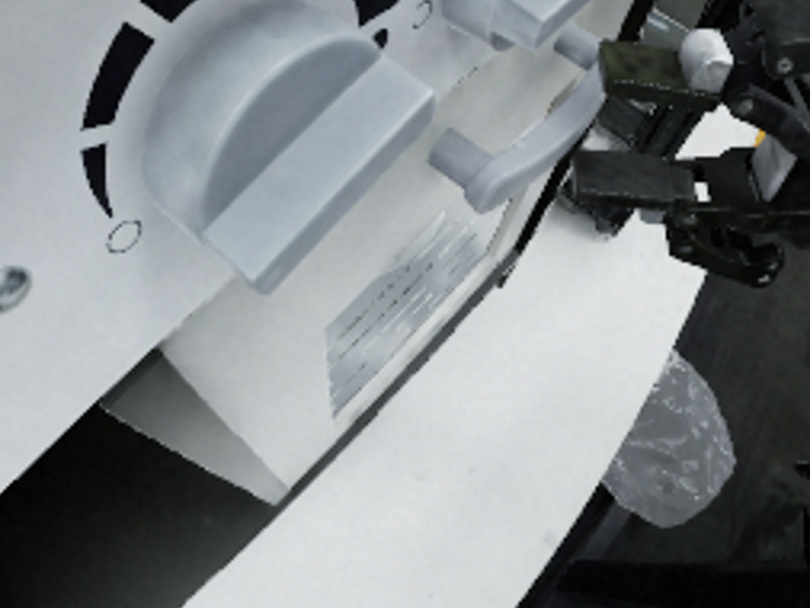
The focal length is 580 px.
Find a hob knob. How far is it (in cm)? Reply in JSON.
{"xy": [305, 97], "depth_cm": 7.3}
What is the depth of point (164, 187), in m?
0.07
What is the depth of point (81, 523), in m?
0.40
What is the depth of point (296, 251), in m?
0.08
